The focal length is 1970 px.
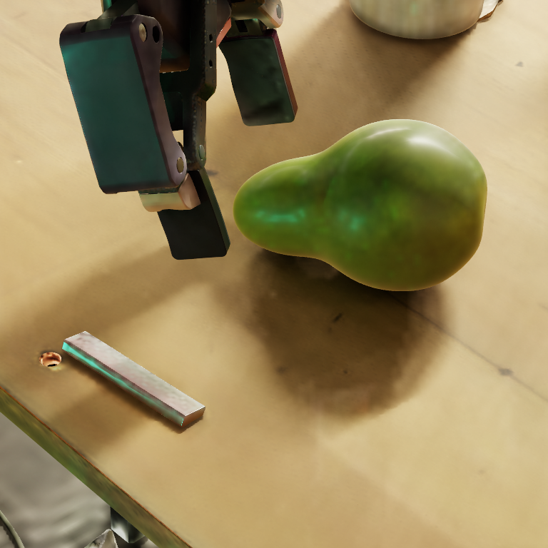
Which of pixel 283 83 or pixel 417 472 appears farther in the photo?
pixel 283 83

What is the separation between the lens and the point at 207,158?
2.636ft

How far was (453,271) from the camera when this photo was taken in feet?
2.372

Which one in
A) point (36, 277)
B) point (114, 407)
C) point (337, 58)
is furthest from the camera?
point (337, 58)

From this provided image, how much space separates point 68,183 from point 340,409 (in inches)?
6.54

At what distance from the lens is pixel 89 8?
0.893 metres

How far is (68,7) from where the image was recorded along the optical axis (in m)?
0.893

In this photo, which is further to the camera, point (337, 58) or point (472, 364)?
point (337, 58)

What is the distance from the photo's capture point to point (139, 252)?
752 mm

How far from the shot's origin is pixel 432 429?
0.681 m

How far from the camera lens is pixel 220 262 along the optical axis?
29.49 inches

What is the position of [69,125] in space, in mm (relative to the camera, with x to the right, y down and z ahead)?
(-85, -62, 818)

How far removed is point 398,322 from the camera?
72.6cm

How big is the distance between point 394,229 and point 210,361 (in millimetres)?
80

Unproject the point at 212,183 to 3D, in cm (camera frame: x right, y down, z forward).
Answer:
(-2.4, -3.6, 79.0)

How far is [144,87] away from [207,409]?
0.389 feet

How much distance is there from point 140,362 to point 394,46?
0.803 feet
